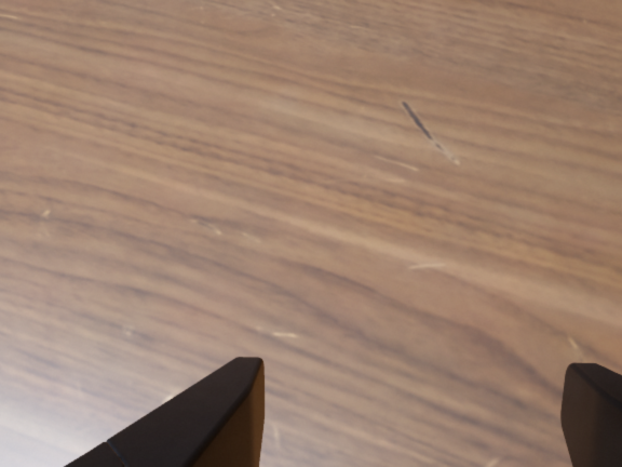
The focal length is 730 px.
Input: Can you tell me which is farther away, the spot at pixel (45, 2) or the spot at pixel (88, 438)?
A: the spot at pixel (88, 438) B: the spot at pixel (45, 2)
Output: B
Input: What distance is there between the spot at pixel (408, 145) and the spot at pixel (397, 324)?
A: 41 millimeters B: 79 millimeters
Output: B
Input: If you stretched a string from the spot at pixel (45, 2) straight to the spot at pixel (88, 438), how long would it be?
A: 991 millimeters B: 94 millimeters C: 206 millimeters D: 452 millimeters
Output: C
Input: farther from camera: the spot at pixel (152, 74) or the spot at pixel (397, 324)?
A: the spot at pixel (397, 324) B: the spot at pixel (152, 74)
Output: B
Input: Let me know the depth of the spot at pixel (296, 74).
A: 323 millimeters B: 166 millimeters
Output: A
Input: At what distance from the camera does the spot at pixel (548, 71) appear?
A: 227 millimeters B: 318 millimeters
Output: B
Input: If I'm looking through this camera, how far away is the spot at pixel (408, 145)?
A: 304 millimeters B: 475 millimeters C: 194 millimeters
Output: A
